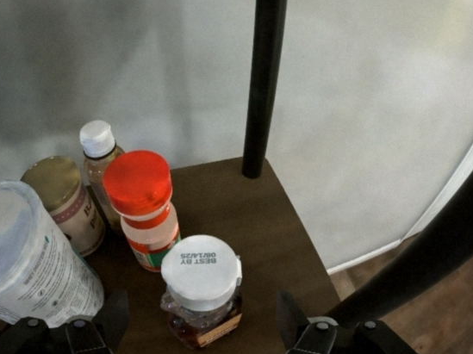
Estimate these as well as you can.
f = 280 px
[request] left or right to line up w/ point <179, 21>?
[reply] left
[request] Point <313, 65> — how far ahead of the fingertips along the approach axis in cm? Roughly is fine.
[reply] approx. 30 cm
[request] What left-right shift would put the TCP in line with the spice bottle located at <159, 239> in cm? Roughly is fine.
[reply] 4 cm left
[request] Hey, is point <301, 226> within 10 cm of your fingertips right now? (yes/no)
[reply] no
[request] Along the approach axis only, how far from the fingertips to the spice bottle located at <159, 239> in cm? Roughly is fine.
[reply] approx. 9 cm
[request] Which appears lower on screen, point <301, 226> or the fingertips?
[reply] the fingertips
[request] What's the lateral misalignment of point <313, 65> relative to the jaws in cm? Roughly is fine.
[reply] 19 cm right
